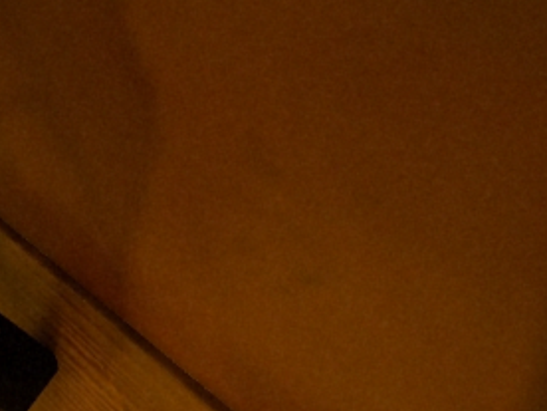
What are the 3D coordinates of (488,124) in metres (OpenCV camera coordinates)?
(0.022, -0.008, 0.087)

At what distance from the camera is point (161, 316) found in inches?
6.07

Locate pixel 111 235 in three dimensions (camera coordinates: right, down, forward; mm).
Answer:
(-35, 6, 161)

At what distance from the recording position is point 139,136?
0.141 meters

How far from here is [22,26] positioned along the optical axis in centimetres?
16.6

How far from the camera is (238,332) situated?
0.134 meters

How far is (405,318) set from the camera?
4.05 inches

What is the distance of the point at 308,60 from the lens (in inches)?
4.09

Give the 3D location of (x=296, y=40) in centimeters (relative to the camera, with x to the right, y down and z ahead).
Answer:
(0.2, -2.1, 10.5)

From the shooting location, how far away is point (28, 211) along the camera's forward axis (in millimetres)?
194

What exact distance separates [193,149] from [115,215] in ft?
0.117

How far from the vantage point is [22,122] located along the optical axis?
0.592ft

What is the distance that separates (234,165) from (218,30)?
20 mm

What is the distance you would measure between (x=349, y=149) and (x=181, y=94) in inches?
1.45

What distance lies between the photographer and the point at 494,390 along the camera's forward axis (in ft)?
0.311
